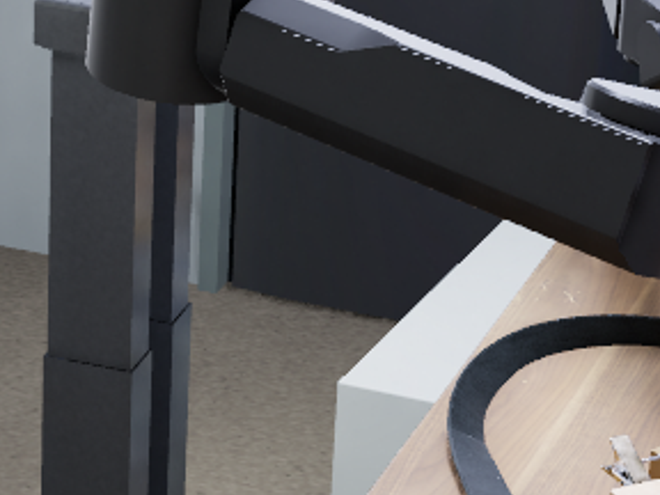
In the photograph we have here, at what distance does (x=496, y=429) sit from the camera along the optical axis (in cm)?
246.3

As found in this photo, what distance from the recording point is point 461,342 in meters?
3.892

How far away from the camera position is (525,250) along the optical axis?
4.156 meters

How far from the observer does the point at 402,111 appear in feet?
6.626

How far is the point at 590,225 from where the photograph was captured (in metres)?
1.947

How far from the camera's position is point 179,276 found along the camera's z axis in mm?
2535

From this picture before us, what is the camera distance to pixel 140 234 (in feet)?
7.938

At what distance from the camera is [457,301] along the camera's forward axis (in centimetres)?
400.1
